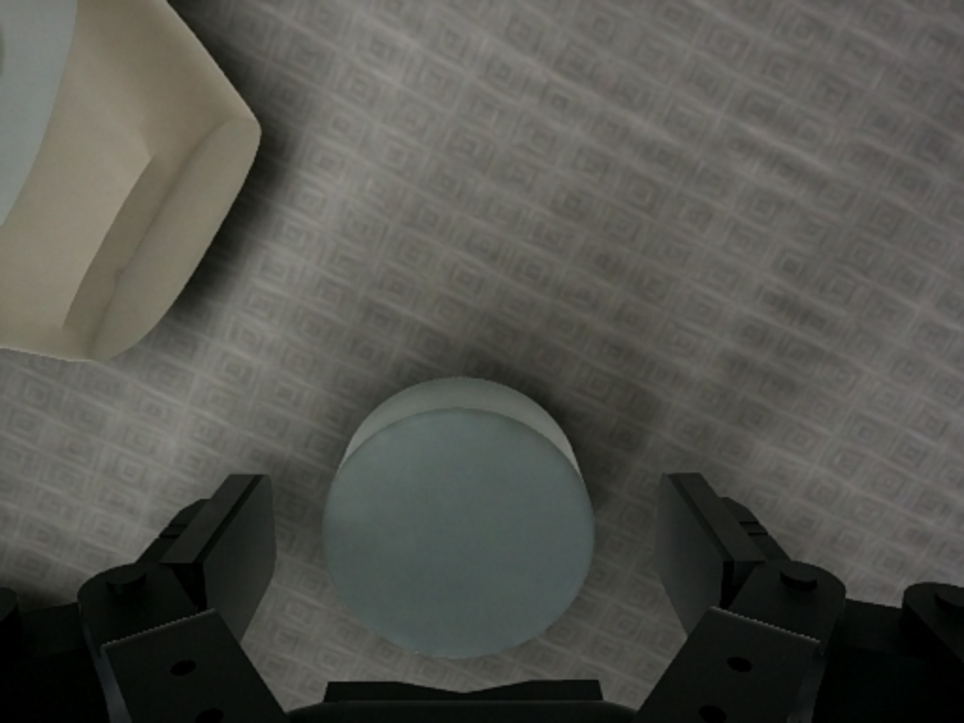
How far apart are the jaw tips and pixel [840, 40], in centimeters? Estimated at 11.5 cm.
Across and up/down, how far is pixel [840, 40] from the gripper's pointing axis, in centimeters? It's 7.0 cm right and 9.0 cm up in the gripper's frame.
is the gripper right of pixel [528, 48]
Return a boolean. False
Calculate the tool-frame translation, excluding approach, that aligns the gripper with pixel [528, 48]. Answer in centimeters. The sideways and vertical offset from the gripper's axis to pixel [528, 48] is 1.2 cm right and 8.9 cm up.
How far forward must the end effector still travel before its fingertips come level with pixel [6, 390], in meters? 0.010 m more.
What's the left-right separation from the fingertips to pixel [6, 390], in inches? For pixel [6, 390]: 3.7 in left.
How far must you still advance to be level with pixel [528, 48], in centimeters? 1.0 cm.
